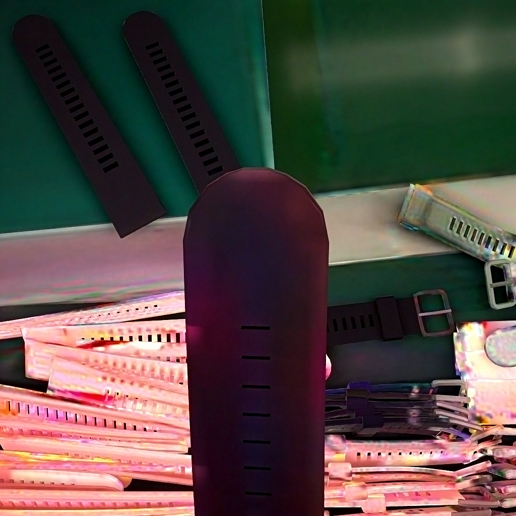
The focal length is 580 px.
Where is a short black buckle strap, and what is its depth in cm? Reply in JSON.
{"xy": [399, 311], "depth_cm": 31.0}
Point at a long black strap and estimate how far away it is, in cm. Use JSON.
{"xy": [143, 30], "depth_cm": 27.0}
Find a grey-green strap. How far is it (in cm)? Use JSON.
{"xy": [432, 213], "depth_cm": 31.3}
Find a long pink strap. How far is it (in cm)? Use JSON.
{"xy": [82, 383], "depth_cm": 27.9}
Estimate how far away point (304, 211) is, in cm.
7.6
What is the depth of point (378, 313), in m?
0.310
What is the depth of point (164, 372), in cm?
28.8
